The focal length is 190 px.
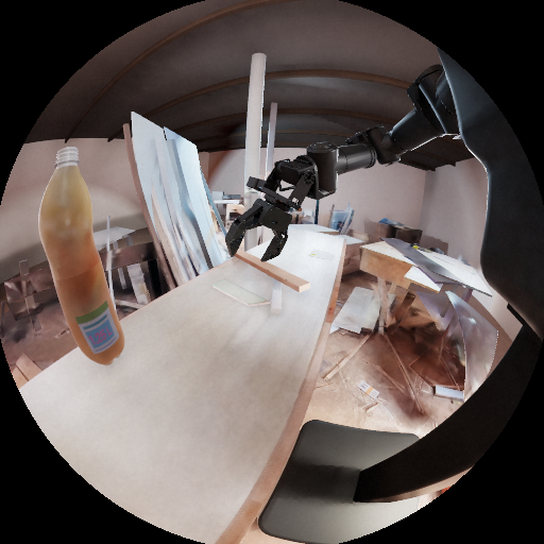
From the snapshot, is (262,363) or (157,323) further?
(157,323)

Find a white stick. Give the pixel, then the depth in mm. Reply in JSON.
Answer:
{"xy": [277, 300], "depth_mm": 420}

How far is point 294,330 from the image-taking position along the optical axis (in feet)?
1.170

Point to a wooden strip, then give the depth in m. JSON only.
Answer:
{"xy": [291, 283], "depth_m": 0.458}

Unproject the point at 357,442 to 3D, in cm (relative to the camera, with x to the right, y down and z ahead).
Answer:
(36.3, 72.4, 53.2)

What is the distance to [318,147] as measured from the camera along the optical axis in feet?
1.176

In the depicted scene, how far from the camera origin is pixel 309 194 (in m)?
0.429

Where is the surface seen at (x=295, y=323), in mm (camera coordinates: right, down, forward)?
(48, 104, 378)

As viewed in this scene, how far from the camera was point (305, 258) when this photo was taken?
75.4 cm

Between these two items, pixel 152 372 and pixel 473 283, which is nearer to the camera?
pixel 152 372

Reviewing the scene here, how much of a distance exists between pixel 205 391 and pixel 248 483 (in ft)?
0.448

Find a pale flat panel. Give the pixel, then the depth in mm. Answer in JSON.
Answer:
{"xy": [239, 291], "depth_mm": 463}

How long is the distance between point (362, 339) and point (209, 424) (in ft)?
5.846

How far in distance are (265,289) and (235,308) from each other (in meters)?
0.114

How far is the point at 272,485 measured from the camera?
0.359 ft

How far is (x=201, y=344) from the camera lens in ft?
0.972

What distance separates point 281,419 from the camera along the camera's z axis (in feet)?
0.627

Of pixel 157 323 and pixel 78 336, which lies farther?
pixel 157 323

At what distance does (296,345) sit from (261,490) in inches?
9.48

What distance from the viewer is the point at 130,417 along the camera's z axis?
147 millimetres
